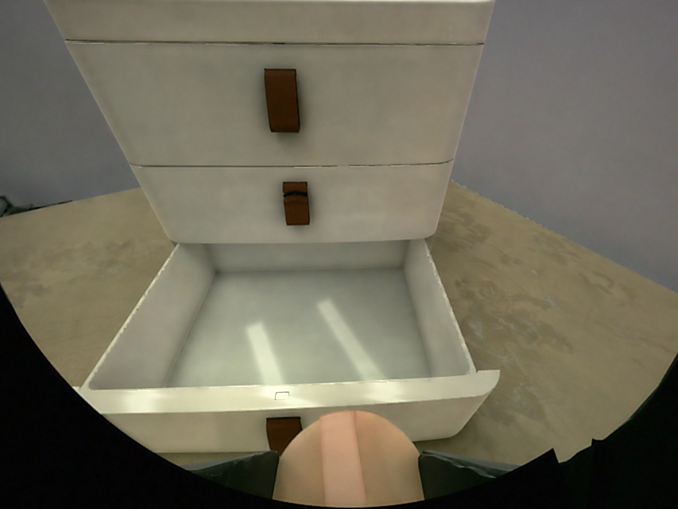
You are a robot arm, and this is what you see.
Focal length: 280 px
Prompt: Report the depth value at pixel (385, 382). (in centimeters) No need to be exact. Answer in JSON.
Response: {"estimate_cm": 17}

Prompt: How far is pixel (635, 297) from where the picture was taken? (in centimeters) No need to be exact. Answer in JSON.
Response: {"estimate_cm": 31}

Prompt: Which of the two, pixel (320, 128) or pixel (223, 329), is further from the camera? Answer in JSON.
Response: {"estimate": "pixel (223, 329)"}

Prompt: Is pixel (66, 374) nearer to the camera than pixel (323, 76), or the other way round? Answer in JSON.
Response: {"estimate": "pixel (323, 76)"}

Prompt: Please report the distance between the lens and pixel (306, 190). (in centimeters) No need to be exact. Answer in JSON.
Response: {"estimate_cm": 23}

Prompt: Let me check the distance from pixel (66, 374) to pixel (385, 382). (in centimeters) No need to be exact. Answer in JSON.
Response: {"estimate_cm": 29}

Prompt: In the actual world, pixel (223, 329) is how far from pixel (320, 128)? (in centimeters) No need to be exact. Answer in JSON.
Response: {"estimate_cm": 21}

